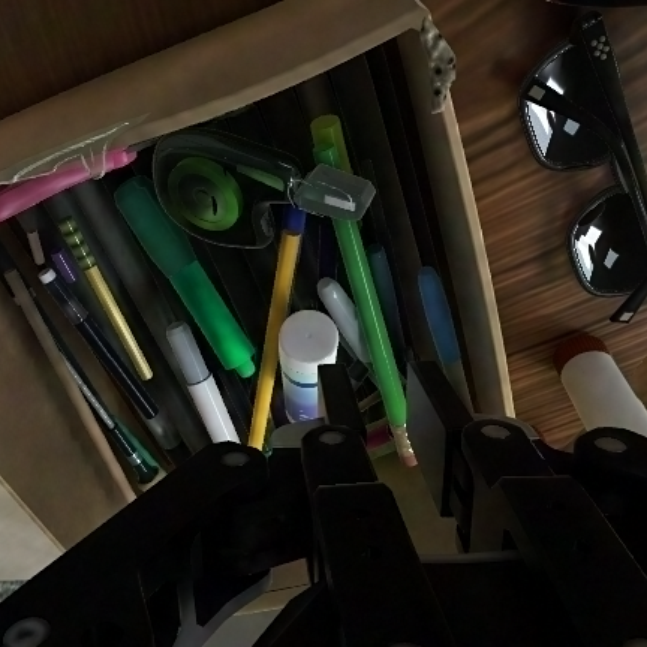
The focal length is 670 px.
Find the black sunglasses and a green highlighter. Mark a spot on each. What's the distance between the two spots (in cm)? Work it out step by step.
Black sunglasses: at (563, 101), depth ~ 26.1 cm
Green highlighter: at (193, 285), depth ~ 27.2 cm
Difference across the image ~ 16.2 cm
Depth difference = 27.2 - 26.1 = 1.1 cm
Total distance = sqrt(difference across the image**2 + depth difference**2) = sqrt(16.2**2 + 1.1**2) = 16.2 cm
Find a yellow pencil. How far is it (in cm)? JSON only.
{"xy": [270, 363], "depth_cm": 28.4}
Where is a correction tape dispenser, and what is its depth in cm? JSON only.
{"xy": [235, 208], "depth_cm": 24.4}
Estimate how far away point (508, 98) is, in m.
0.279
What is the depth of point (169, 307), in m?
0.313
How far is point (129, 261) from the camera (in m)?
0.298
